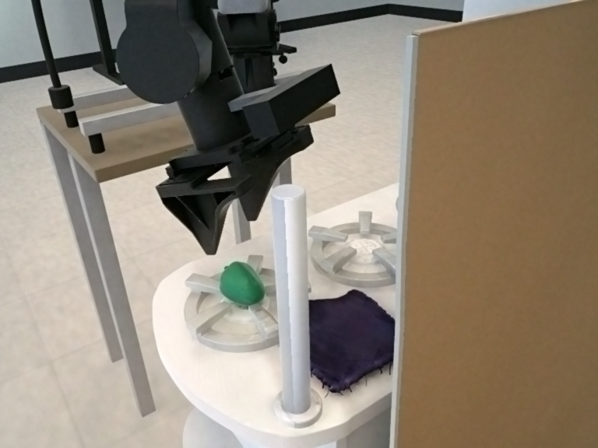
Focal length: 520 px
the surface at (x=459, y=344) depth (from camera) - 0.37 m
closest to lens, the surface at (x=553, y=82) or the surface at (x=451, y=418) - the surface at (x=553, y=82)
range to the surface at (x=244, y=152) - 0.41 m
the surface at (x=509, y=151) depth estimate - 0.32 m
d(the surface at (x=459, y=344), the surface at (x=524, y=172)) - 0.13 m
